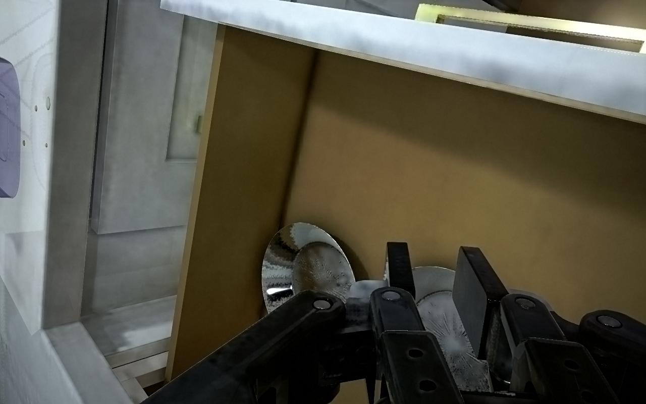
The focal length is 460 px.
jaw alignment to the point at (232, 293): Left 15 cm / down 17 cm.
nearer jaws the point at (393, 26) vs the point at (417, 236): The point at (393, 26).
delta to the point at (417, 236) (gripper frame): Right 3 cm / down 7 cm / forward 21 cm.
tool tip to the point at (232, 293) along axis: 28 cm.
